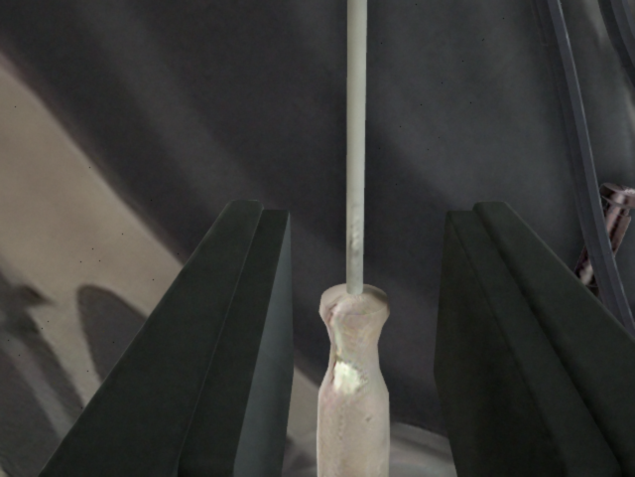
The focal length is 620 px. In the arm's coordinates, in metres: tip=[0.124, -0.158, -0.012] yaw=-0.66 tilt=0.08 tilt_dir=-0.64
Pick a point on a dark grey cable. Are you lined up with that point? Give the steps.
Dark grey cable: at (590, 207)
Spot straight below the gripper: (339, 185)
Gap right in the image ≈ 0.041 m
Gap up in the image ≈ -0.001 m
Image right, in the arm's axes = (cos(yaw), sin(yaw)) = (cos(-0.66), sin(-0.66)) = (0.790, -0.613)
Image up, in the arm's axes = (-sin(yaw), cos(yaw)) = (0.613, 0.790)
Move = gap right × image right + gap up × image up = 0.041 × (0.790, -0.613) + (-0.001) × (0.613, 0.790) = (0.032, -0.026) m
Goal = tip + move = (0.124, -0.158) + (0.032, -0.026) = (0.156, -0.184) m
Length of the move = √(0.032² + (-0.026)²) = 0.041 m
Lined up (within 0.02 m)? 0.041 ≥ 0.02, so no
